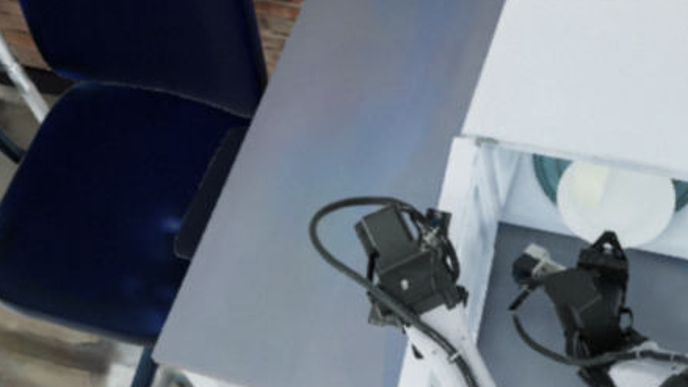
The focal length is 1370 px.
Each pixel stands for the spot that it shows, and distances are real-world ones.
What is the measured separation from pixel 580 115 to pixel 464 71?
0.416 metres

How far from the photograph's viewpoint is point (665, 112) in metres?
1.751

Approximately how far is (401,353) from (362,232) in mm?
475

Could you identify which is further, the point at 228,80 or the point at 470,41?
the point at 228,80

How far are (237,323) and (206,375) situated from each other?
0.288 ft

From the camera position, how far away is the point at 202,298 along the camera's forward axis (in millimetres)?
2043

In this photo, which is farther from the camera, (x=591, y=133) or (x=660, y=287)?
(x=660, y=287)

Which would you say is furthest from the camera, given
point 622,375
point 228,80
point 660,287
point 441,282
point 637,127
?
point 228,80

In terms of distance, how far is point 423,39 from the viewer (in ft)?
7.240

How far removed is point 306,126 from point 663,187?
1.930 ft

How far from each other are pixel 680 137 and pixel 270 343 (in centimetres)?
65.7

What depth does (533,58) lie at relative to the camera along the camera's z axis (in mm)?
1830

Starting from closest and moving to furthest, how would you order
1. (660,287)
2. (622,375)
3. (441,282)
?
1. (441,282)
2. (622,375)
3. (660,287)

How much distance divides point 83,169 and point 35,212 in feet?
0.393

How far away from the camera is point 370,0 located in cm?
226.8

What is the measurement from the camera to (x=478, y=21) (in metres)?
2.205

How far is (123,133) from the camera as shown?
2591mm

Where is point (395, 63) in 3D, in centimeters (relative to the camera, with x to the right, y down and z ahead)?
(8.3, -20.9, 219.4)

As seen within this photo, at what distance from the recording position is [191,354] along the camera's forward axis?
1999 millimetres

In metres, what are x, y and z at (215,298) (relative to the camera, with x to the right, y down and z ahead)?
(-0.192, 0.157, 2.039)

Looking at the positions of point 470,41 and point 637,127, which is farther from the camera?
point 470,41

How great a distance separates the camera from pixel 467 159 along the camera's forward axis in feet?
5.815

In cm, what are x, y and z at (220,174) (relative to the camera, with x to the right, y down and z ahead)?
(-20.7, -3.1, 228.5)
